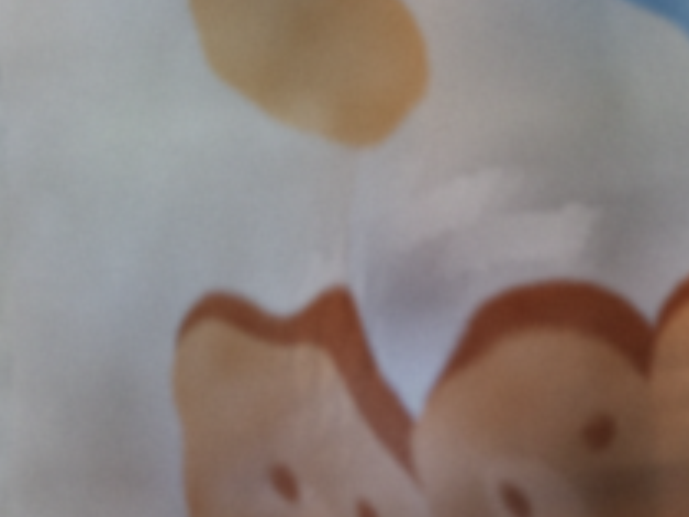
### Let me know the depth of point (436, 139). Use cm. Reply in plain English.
Measured from the camera, point (436, 139) is 12.5 cm away.

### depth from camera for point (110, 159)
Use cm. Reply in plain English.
From where the picture was taken, point (110, 159) is about 13.7 cm away.

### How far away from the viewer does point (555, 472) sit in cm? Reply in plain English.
The camera sees point (555, 472) at a depth of 11.7 cm.

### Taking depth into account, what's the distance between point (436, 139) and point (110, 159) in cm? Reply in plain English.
Point (436, 139) and point (110, 159) sit about 2.3 cm from each other.

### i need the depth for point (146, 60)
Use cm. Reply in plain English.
Point (146, 60) lies at roughly 13.7 cm from the camera.

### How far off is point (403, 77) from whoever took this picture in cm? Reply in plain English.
In this image, the depth of point (403, 77) is roughly 12.7 cm.

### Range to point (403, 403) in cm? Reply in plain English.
Point (403, 403) lies at roughly 12.1 cm from the camera.

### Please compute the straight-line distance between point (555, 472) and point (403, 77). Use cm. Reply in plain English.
In the real scene, point (555, 472) and point (403, 77) are separated by 2.5 cm, point to point.

